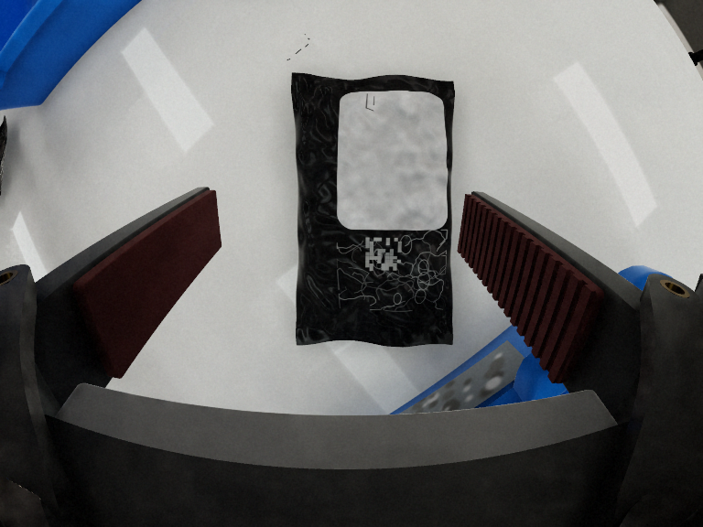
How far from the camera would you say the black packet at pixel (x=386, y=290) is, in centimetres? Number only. 15
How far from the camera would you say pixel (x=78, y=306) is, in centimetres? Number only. 4
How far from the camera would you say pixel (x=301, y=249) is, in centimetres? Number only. 16
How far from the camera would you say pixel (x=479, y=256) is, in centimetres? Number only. 10
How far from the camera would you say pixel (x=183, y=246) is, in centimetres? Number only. 8
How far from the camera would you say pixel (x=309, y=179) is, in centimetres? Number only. 15
